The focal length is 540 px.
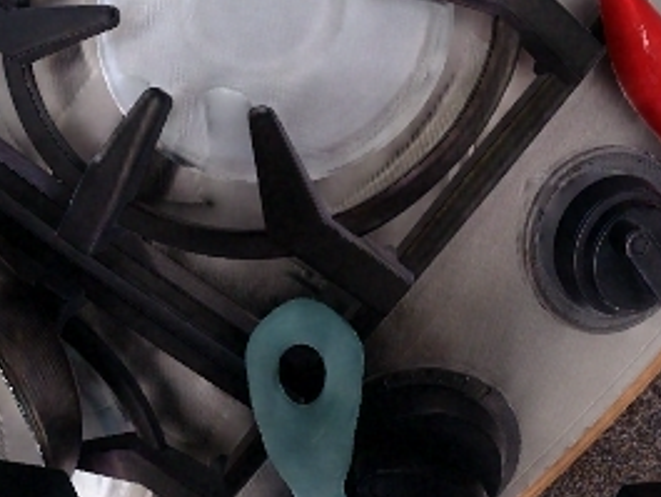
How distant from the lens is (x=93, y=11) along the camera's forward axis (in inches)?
3.82

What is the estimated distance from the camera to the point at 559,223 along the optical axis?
12.0cm

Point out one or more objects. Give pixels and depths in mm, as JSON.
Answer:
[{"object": "stove knob", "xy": [642, 250], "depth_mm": 103}]

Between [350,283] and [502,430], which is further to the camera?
[502,430]

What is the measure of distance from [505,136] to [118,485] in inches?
5.64

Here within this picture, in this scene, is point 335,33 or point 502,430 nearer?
point 335,33

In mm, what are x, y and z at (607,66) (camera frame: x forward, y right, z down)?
(114, 65, -46)

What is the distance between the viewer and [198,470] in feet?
0.431

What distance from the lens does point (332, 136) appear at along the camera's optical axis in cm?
11.5

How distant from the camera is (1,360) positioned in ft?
0.276

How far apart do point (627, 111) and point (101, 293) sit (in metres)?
0.135

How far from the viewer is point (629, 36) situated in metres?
0.094

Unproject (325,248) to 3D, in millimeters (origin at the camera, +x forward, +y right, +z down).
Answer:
(108, -1, 0)

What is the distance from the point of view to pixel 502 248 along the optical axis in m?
0.126

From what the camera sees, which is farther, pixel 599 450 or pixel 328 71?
pixel 599 450

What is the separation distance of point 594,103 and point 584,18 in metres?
0.021

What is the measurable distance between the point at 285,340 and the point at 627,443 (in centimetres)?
85.6

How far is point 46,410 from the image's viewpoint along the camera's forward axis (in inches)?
3.82
